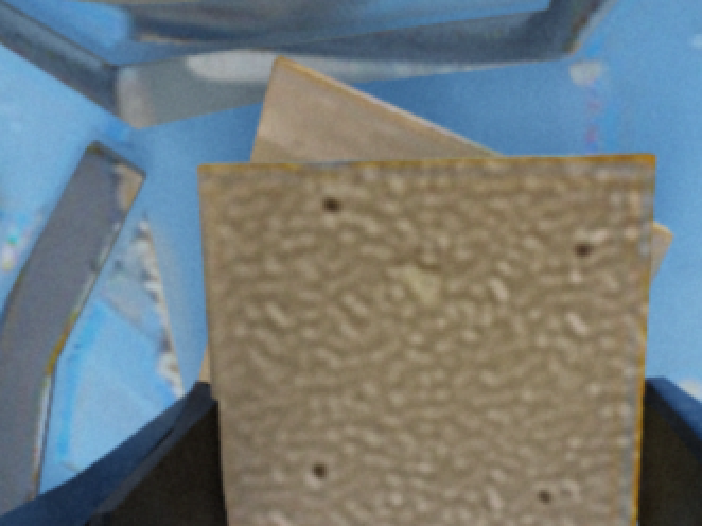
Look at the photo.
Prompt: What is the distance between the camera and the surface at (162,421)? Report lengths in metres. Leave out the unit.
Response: 0.129

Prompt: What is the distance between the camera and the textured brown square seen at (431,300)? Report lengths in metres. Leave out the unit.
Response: 0.134

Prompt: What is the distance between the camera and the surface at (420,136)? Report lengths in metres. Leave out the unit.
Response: 0.147

